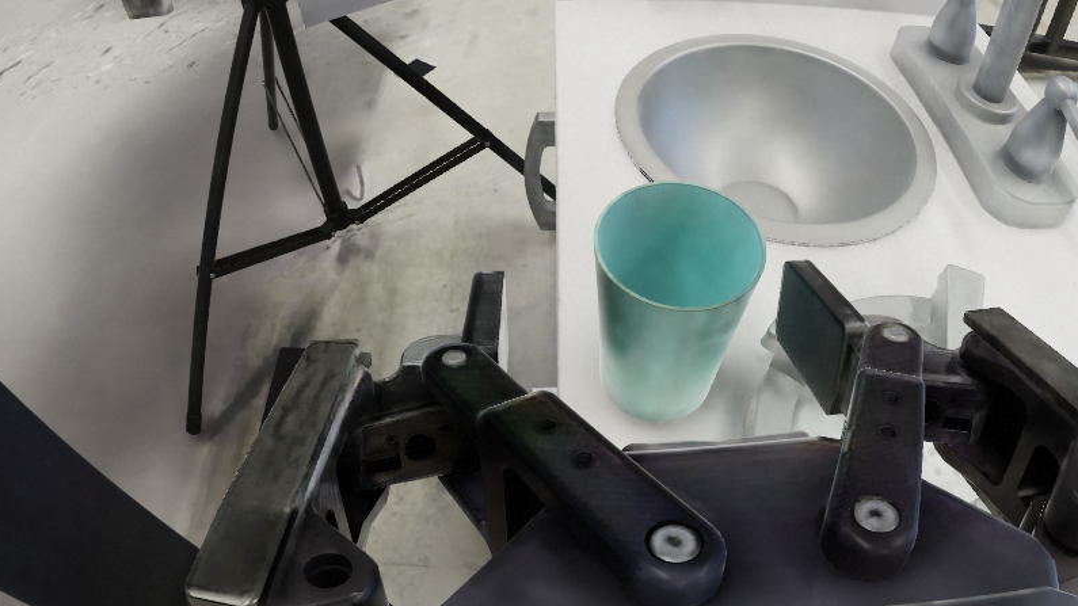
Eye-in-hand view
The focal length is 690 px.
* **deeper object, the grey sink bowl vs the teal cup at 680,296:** grey sink bowl
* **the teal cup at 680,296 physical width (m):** 0.04
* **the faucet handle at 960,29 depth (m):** 0.32
